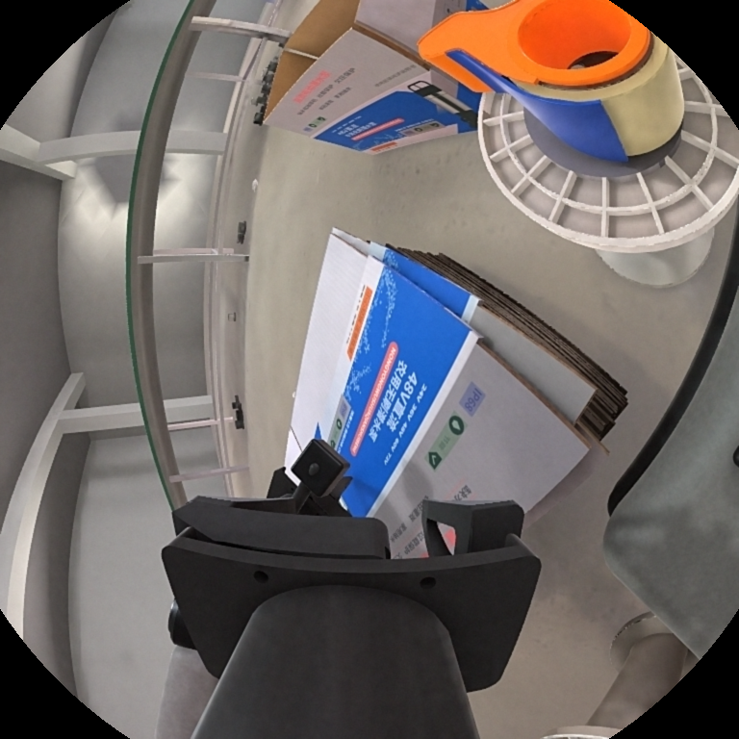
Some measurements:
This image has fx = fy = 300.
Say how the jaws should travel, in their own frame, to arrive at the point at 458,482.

The TCP reaches the point at 458,482 after a tool-frame translation of 0.083 m to the right, 0.015 m down and 0.082 m forward.

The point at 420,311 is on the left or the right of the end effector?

Right for the point at 420,311.

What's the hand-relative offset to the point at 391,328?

The fingertips need to go 0.028 m to the right, 0.124 m up and 0.141 m forward.

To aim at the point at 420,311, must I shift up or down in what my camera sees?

Move the hand up.

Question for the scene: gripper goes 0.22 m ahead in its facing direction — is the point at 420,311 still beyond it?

no

